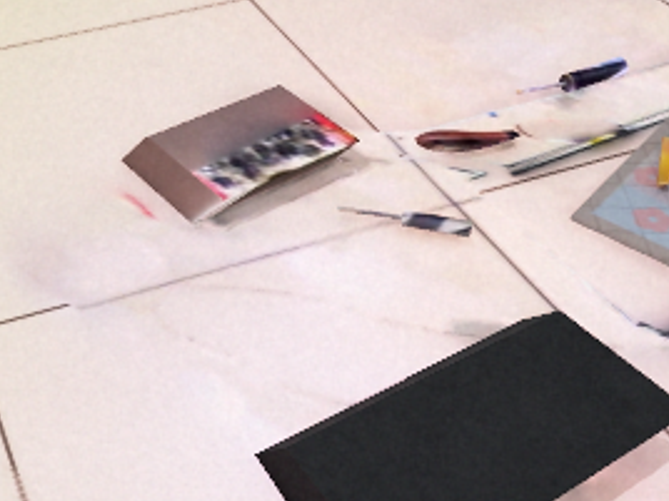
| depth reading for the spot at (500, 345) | 0.774 m |
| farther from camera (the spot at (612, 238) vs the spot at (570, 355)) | the spot at (612, 238) |
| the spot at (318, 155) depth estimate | 0.918 m |
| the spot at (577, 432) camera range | 0.706 m |
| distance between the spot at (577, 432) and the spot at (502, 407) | 0.046 m |
